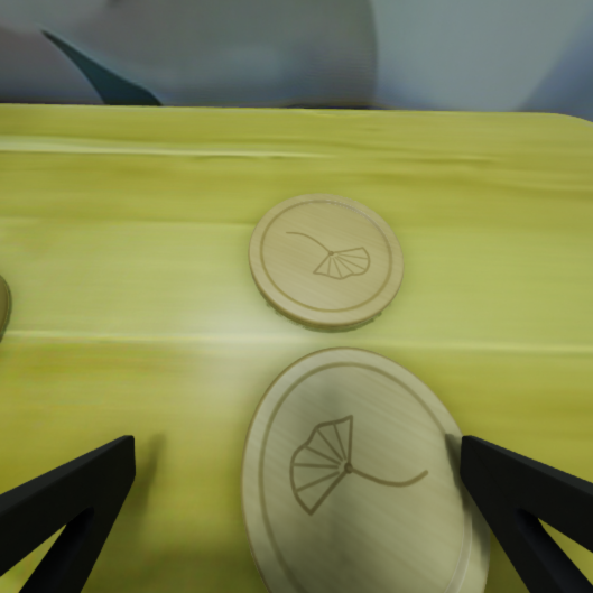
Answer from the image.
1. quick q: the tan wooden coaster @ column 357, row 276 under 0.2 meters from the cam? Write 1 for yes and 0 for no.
1
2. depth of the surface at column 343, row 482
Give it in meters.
0.077 meters.
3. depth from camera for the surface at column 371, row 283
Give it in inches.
4.0 inches.
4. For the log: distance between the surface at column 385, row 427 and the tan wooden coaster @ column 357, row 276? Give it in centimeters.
5.9 centimeters.
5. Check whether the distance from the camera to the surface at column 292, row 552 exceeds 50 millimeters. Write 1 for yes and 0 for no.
1
